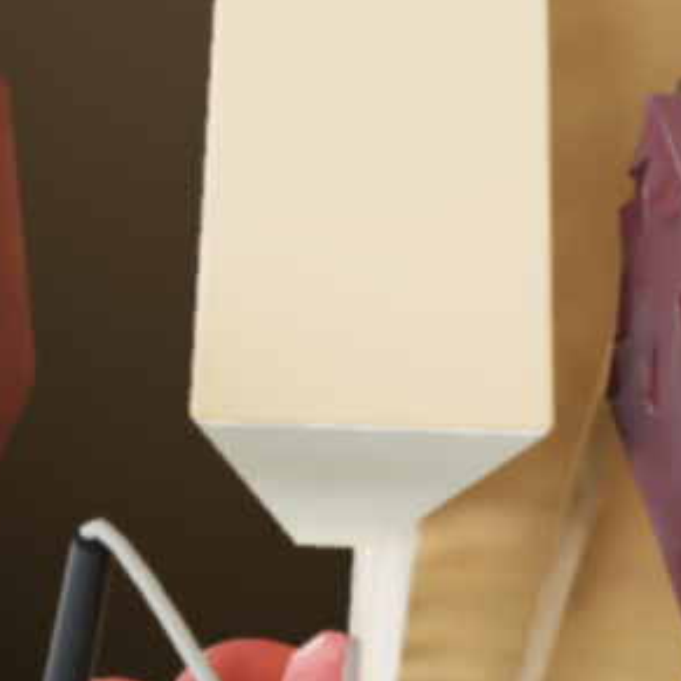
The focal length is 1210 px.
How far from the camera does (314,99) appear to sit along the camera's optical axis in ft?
0.21

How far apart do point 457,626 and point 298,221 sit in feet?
0.42

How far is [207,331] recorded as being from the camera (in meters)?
0.06

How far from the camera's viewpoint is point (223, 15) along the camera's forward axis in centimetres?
6.6

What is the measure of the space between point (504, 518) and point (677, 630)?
2.8 centimetres

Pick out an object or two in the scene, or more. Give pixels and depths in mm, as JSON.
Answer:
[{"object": "small light-brown board", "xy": [338, 314], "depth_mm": 62}]

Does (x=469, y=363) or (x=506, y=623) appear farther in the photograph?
(x=506, y=623)

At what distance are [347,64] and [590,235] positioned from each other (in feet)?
0.19

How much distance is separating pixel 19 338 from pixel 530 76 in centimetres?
3.6

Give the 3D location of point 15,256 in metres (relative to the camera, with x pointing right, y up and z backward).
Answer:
(-0.020, 0.005, -0.075)

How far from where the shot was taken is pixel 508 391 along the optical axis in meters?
0.06

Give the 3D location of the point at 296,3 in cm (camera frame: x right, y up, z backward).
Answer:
(-0.2, 1.9, -6.6)

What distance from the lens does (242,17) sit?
0.07 meters

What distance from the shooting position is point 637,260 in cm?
7.0

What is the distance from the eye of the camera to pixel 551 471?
148 mm

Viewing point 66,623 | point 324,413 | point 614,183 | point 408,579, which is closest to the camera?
point 324,413

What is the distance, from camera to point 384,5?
6.6 cm

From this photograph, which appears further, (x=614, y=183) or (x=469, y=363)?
(x=614, y=183)
